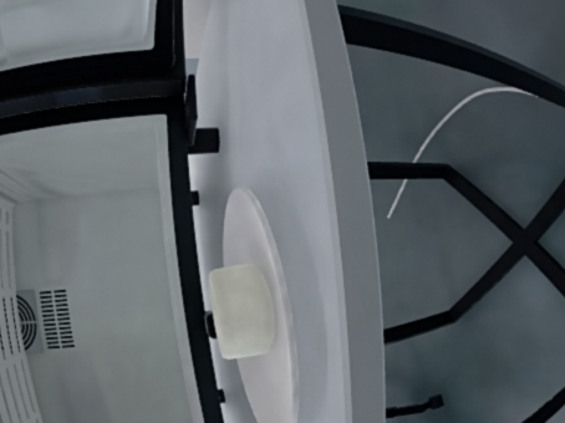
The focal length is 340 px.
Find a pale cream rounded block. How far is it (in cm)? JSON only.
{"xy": [243, 314], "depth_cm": 17.6}
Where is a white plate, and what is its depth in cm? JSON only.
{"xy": [269, 403], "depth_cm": 19.9}
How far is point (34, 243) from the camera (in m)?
0.426
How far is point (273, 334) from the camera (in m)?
0.187
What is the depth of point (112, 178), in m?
0.412
